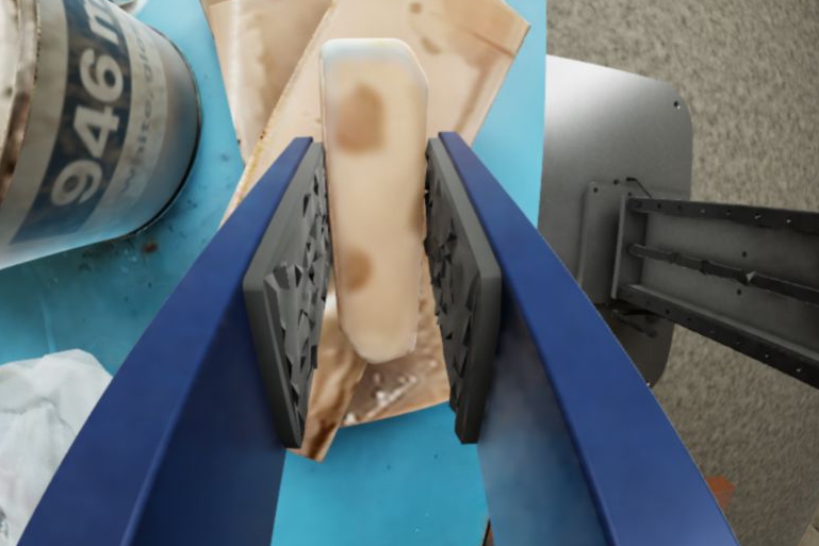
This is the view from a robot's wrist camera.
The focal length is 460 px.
Query: How long would the small block @ [375, 155] be if I held it up to a ruler?
Options: 63 mm | 31 mm
Result: 63 mm
Query: What would you say the width of the small block @ [375, 155] is? Measure in mm.
Result: 18 mm
